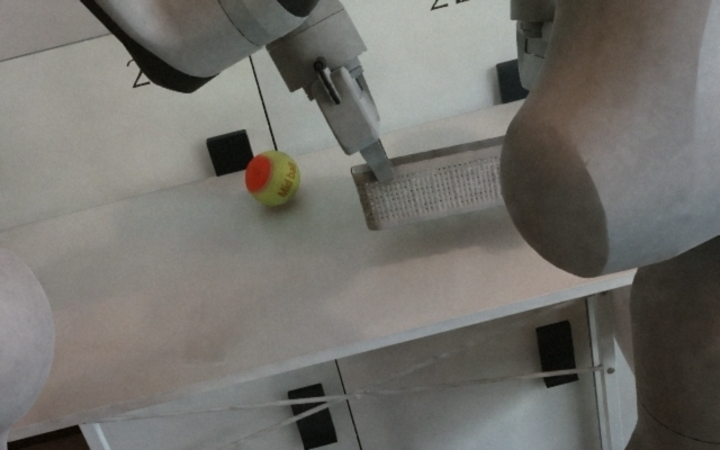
Determine whether the tennis ball @ [270, 171] is positioned farther from the camera than the surface at [450, 384]. True or false?
=> false
Which is closer to where the photo was taken from, the surface at [104, 340] or the surface at [137, 168]?
=> the surface at [104, 340]
Tell me how far it is between the surface at [281, 369] and the tennis ball @ [270, 171].
=> 0.28 m
